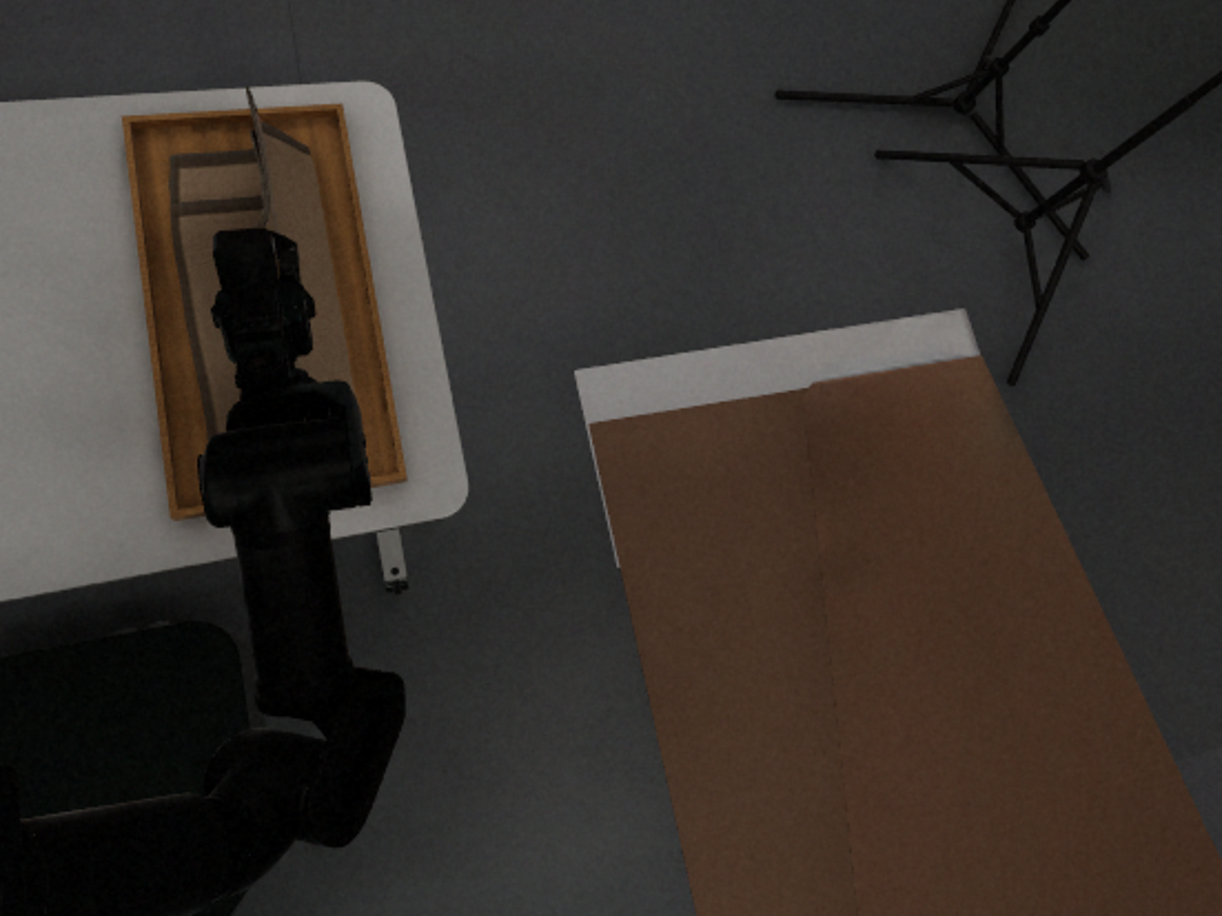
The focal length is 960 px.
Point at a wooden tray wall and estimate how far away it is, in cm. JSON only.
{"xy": [129, 158], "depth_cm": 115.7}
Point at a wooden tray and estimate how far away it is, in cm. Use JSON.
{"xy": [171, 340], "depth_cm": 113.3}
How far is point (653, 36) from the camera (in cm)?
236.2
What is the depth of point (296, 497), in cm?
76.0
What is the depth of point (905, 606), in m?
2.118
